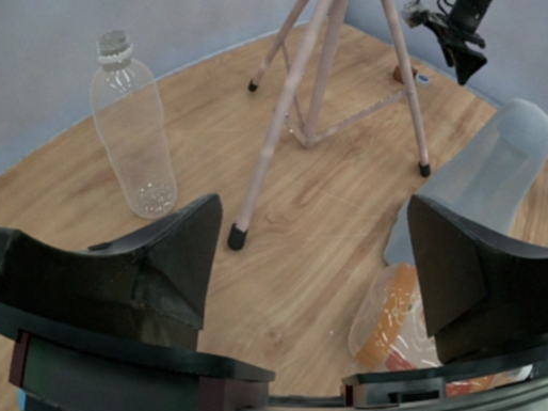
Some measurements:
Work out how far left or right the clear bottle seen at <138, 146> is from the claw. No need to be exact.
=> 15 cm to the left
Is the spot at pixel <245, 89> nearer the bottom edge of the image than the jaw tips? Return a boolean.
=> false
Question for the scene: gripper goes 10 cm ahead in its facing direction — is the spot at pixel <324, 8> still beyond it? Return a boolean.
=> true
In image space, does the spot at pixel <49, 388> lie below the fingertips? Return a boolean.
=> true
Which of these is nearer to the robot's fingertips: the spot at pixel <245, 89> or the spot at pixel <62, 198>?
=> the spot at pixel <62, 198>
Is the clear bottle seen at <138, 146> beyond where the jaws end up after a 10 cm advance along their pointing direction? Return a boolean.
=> false
